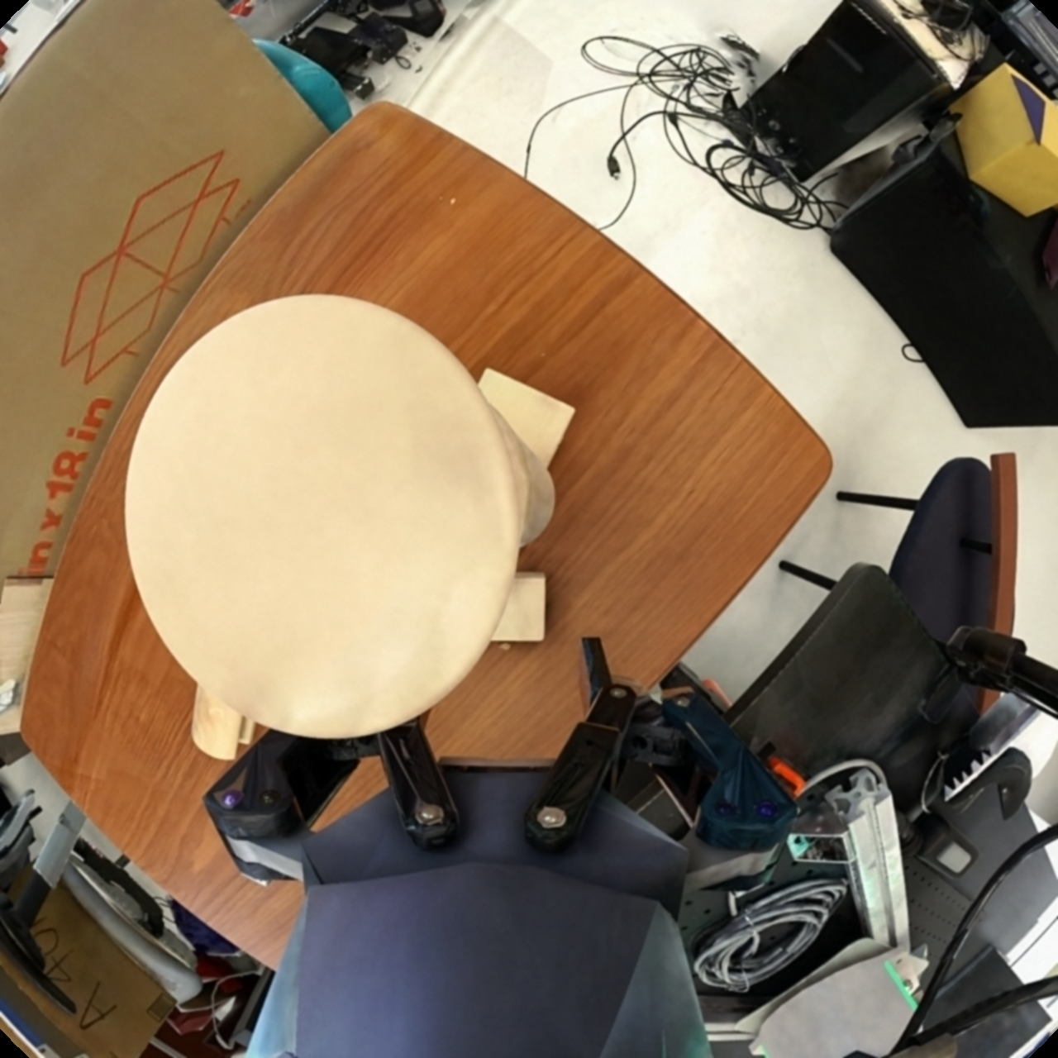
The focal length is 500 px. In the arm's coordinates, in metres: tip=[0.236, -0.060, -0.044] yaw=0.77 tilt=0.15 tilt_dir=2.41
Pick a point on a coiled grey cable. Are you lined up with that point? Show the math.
Coiled grey cable: pixel (758, 968)
Where the gripper would land: (512, 627)
Offset right in the picture: about 0.218 m
Offset up in the picture: about -0.363 m
Picture right, in the arm's axes = (cos(yaw), sin(yaw)) = (cos(0.77), sin(0.77)) = (0.718, 0.696)
Picture up, in the arm's axes = (-sin(yaw), cos(yaw)) = (-0.696, 0.718)
Move = offset right * picture right + offset up * picture up = 0.218 * (0.718, 0.696) + (-0.363) * (-0.696, 0.718) = (0.409, -0.109) m
Target = tip + move = (0.236, -0.060) + (0.409, -0.109) = (0.645, -0.169) m
Length of the move = sqrt(0.409^2 + (-0.109)^2) = 0.423 m
Lined up (within 0.02 m)? 0.423 >= 0.02, so no
